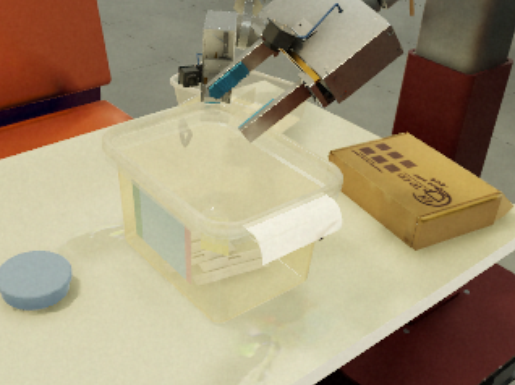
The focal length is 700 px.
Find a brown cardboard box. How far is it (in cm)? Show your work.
Pixel: (404, 170)
Edges: (341, 147), (474, 231)
Size in pixels = sqrt((474 - 341)**2 + (231 - 147)**2) = 157 px
Actual size ~ 22.4 cm
Distance from the camera = focal length * actual size / size in pixels = 700 * 22.4 / 157 = 99.9 cm
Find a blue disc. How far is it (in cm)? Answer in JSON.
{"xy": [49, 285], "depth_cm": 80.5}
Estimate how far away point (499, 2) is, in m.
1.12
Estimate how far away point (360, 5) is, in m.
0.70
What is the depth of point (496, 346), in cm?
138.3
